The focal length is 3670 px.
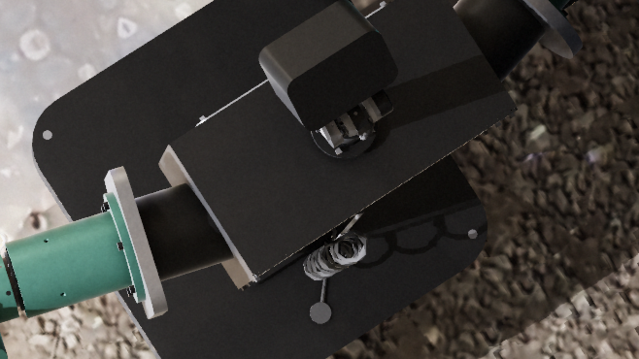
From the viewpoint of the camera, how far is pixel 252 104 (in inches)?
146.34

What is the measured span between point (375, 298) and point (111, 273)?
3.629ft

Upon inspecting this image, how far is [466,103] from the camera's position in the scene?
3735 millimetres

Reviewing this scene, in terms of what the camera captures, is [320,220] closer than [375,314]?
Yes

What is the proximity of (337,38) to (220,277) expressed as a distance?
1305 mm

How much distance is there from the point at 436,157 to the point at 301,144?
13.8cm

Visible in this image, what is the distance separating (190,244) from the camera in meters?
3.757

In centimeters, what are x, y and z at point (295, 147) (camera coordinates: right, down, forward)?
(-2.4, -3.2, 371.8)

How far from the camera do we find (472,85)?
373.7cm

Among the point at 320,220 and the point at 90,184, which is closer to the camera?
the point at 320,220

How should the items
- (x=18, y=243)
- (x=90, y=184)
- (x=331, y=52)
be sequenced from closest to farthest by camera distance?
(x=331, y=52), (x=18, y=243), (x=90, y=184)

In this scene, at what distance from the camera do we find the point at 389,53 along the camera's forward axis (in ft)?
11.641

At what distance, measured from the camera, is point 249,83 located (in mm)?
4826

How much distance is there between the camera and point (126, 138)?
15.773 ft

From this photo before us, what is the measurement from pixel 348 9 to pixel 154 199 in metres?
0.342

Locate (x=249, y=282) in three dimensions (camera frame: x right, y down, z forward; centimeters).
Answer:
(-7.4, 10.8, 384.2)

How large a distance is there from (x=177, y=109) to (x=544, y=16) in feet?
3.713

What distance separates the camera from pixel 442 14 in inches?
147.24

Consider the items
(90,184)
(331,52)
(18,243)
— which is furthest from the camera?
(90,184)

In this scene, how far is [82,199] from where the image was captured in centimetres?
479.7

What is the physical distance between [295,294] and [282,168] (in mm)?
1108

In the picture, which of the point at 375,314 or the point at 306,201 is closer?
the point at 306,201

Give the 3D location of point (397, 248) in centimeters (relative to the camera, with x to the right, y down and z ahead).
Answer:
(10.3, 9.1, 482.7)
